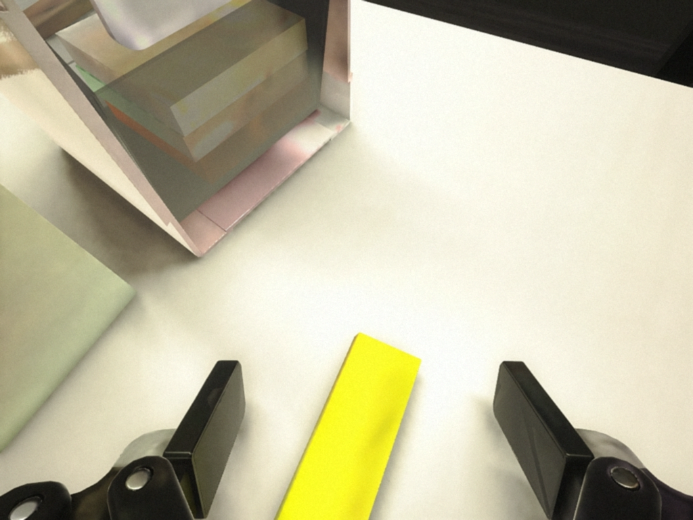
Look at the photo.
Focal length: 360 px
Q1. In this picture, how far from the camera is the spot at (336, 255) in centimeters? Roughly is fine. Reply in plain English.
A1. Close to 16 cm.

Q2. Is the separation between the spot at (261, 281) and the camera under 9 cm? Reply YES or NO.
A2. NO

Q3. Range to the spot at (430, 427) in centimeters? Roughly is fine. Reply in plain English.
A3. About 13 cm from the camera.

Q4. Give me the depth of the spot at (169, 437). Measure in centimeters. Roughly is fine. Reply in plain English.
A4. 9 cm.

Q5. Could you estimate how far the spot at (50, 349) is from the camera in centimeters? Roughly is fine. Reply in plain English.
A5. The camera is 12 cm from the spot at (50, 349).

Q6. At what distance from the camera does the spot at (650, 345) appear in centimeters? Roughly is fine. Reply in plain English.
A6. The camera is 14 cm from the spot at (650, 345).

